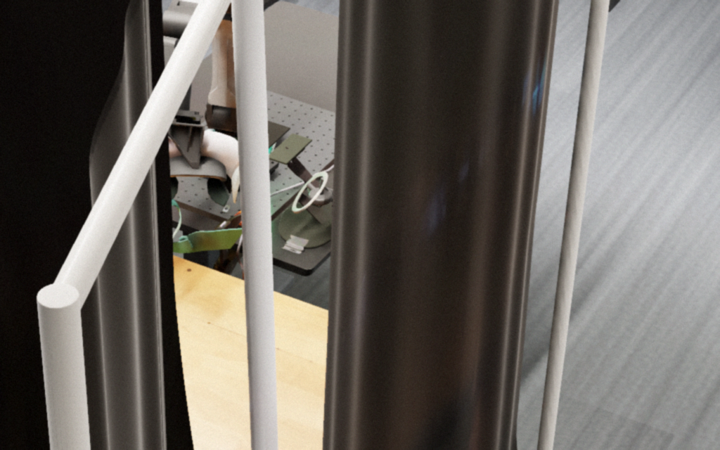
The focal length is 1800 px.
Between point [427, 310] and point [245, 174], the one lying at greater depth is point [427, 310].
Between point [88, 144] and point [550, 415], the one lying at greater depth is point [550, 415].
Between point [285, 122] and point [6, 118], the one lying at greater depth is point [285, 122].
